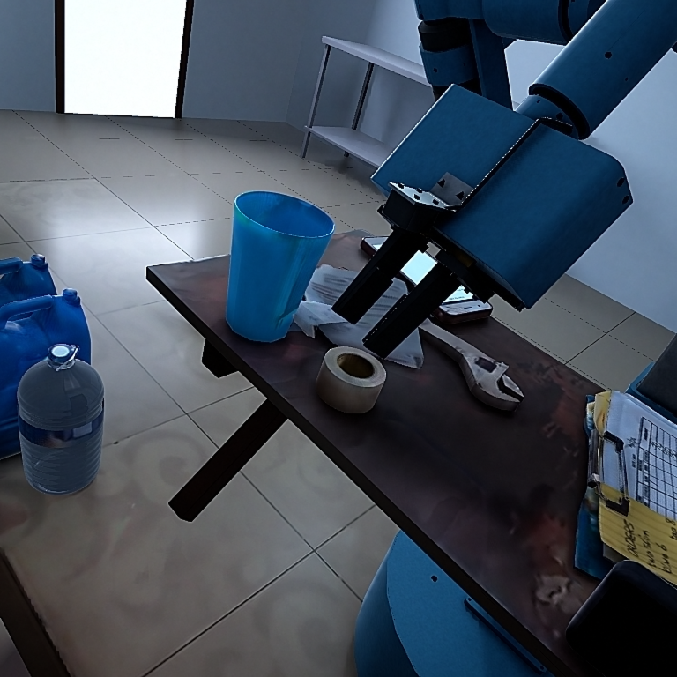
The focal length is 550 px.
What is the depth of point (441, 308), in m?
0.538
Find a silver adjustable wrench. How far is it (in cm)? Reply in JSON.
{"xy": [479, 382], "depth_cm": 45.0}
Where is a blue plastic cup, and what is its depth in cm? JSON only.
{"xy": [278, 285], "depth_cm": 38.8}
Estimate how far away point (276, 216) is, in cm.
42.5
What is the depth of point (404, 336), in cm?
35.8
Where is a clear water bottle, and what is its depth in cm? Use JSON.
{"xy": [70, 456], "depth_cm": 126.1}
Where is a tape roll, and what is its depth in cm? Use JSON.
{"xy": [356, 385], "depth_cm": 37.1}
